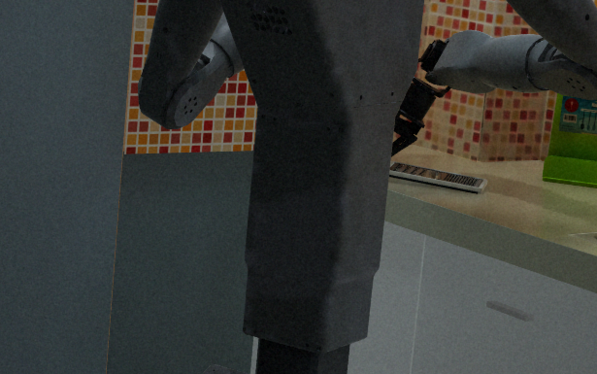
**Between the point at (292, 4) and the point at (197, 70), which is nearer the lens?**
The point at (292, 4)

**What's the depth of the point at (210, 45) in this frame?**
3.2 meters

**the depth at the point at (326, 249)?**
2.9 meters

